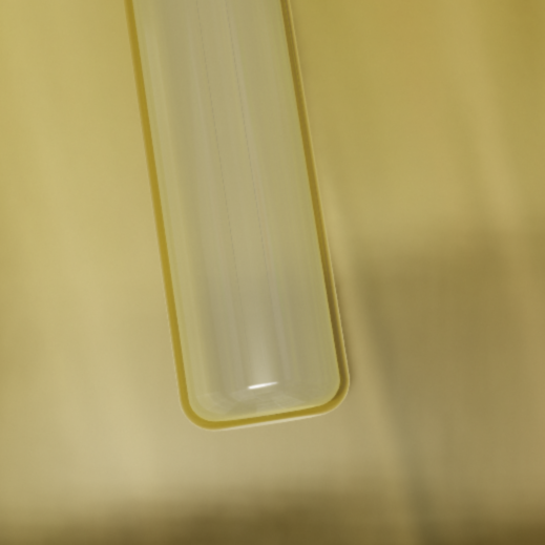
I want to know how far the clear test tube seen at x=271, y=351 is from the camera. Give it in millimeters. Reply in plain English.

Roughly 107 mm from the viewpoint.

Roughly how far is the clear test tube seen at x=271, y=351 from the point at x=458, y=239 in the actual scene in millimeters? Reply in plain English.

33 mm

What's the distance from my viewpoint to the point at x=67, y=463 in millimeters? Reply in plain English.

The depth is 125 mm.

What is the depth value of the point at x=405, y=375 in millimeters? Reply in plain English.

It's about 125 mm away.

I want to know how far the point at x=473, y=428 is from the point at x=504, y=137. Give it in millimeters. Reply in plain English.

~37 mm

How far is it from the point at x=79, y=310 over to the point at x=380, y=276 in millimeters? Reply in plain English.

Around 38 mm.

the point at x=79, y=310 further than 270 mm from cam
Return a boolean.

False

